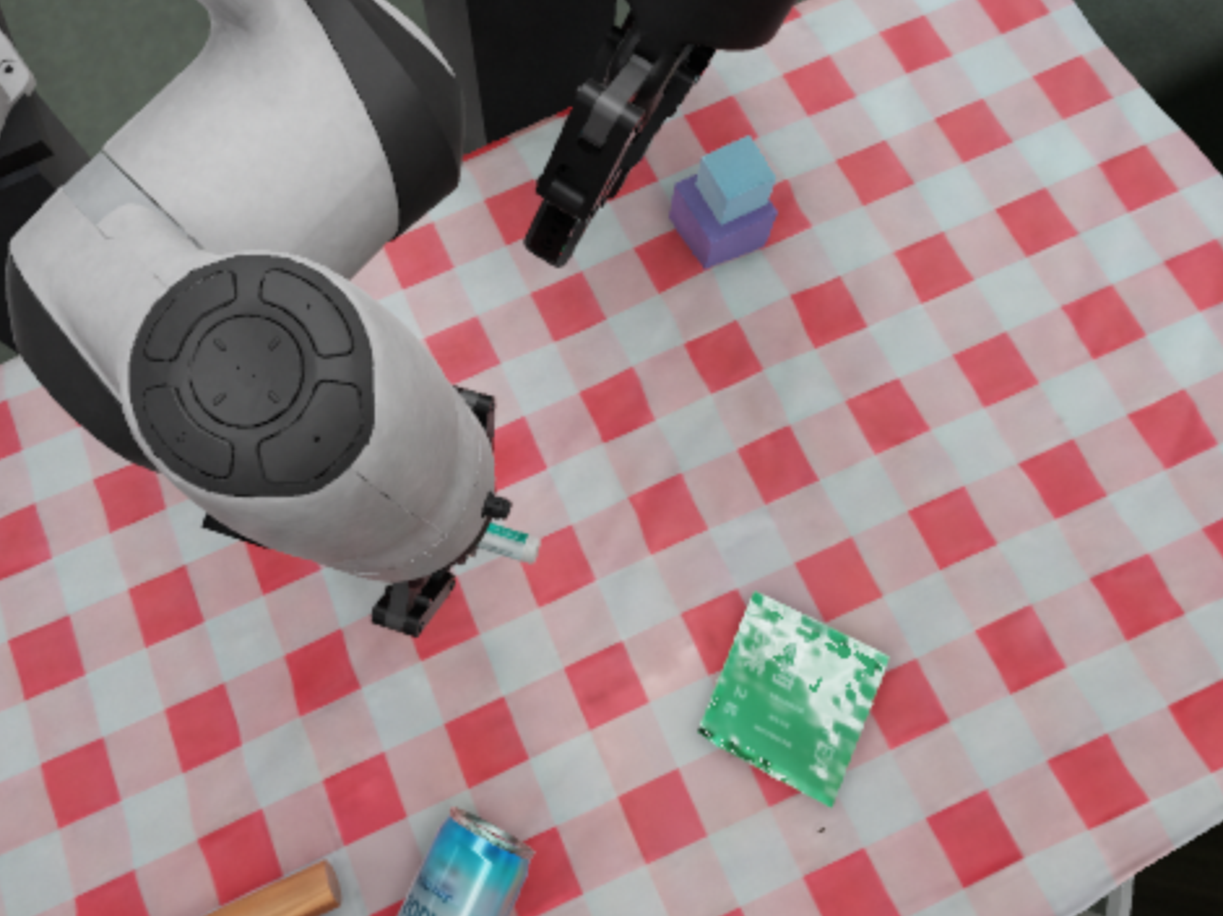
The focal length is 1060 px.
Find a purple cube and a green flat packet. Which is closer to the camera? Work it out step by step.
Purple cube: pixel (735, 238), depth ≈ 71.0 cm
Green flat packet: pixel (828, 677), depth ≈ 64.2 cm
Depths: 64.2 < 71.0
Closer: green flat packet
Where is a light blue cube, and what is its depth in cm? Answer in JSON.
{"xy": [745, 183], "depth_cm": 67.1}
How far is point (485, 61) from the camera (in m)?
0.941
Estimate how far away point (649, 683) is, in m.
0.659
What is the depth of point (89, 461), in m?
0.726
